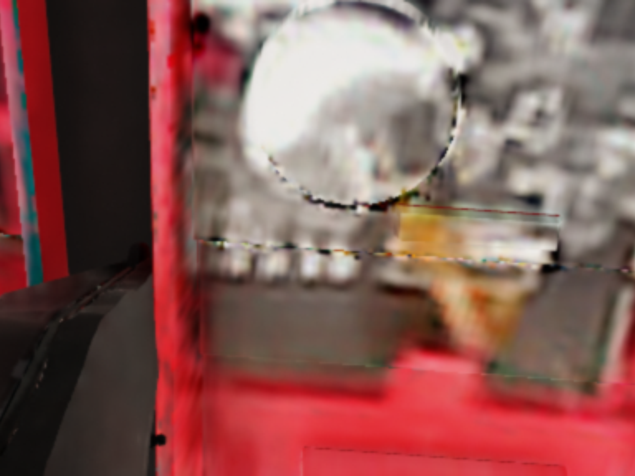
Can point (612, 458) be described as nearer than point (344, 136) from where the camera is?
No

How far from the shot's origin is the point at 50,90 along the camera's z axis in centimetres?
10.7

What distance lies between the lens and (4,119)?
0.106 metres

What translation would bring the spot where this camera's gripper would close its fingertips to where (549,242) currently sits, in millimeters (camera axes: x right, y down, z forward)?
(10, -5, -10)

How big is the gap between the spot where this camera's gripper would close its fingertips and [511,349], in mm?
12

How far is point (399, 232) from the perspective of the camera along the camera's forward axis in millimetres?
99

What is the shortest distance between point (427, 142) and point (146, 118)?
0.127 feet

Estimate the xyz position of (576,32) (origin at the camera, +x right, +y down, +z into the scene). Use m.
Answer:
(0.026, -0.020, 0.092)

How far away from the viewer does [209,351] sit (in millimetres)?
112

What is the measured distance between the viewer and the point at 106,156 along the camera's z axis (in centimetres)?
11.7

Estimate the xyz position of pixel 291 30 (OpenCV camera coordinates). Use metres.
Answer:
(-0.002, -0.020, 0.090)

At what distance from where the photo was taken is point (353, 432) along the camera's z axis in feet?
0.385

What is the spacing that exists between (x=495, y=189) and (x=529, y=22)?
0.058 feet

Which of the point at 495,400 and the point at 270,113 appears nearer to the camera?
the point at 270,113

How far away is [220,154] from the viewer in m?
0.100

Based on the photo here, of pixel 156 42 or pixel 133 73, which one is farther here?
pixel 133 73

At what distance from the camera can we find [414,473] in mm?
115

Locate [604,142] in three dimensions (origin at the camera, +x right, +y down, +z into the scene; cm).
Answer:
(3.0, -1.0, 9.6)

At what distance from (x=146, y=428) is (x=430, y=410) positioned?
0.036 meters

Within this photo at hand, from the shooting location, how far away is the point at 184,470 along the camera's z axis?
0.113m

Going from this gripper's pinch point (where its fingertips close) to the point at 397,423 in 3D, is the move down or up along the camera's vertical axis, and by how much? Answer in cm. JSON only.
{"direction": "down", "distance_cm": 1.8}

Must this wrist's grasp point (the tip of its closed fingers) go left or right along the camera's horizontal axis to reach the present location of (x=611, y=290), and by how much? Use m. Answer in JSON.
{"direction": "right", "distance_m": 0.019}

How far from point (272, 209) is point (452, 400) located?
0.112 feet

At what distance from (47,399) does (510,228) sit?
5.1 centimetres

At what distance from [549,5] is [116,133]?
0.054 m
